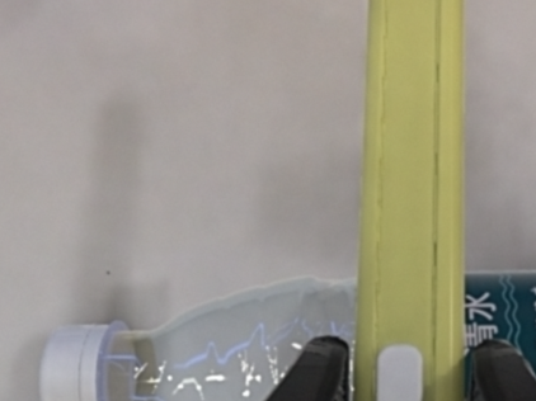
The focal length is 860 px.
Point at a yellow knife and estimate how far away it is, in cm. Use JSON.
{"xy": [421, 76], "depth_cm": 12.5}
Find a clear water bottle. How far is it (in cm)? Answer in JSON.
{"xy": [80, 352], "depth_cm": 23.7}
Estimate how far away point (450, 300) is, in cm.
11.6
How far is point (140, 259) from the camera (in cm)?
28.9
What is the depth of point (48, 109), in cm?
30.1
